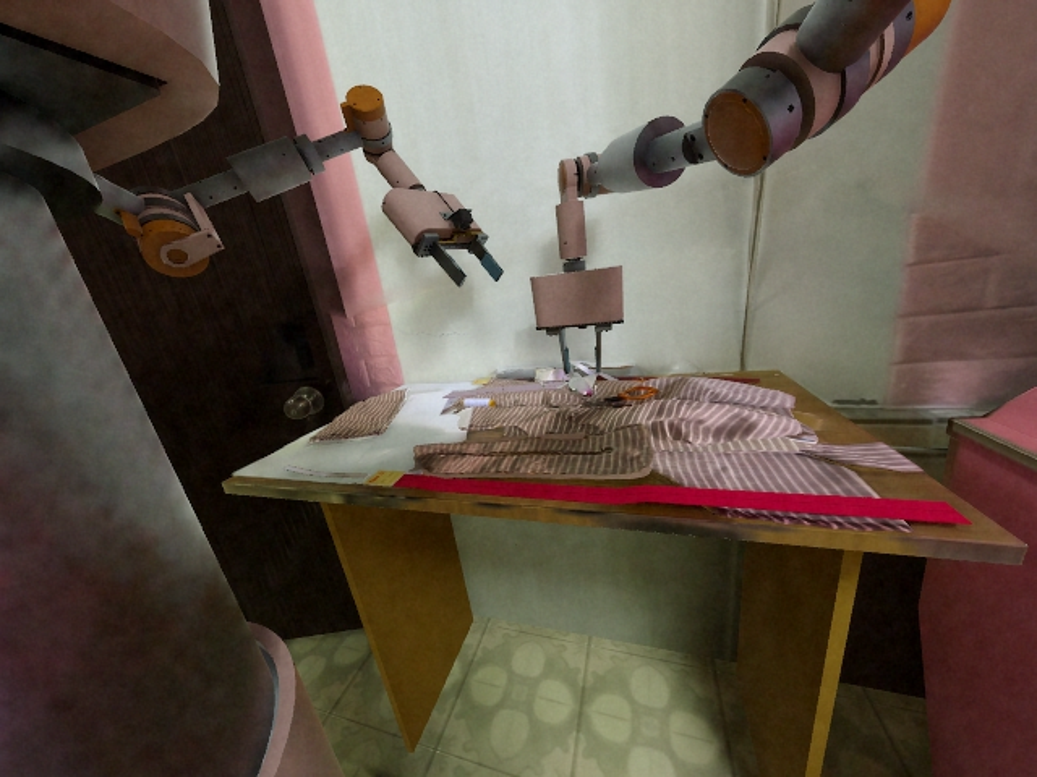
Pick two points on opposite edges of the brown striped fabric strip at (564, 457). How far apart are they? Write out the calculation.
Physical size ≈ 27.9 cm
Opposite edges: (422, 472), (652, 449)
Apparent size = √((652 - 422)² + (472 - 449)²) = 231 px
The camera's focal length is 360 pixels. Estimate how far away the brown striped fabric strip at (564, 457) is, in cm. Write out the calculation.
Distance = focal length · physical size / apparent size = 360 · 27.9 / 231 = 43.5 cm
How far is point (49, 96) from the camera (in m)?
0.094
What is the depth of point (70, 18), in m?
0.074
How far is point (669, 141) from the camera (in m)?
0.309
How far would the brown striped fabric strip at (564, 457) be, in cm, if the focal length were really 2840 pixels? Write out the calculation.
Distance = focal length · physical size / apparent size = 2840 · 27.9 / 231 = 343.0 cm
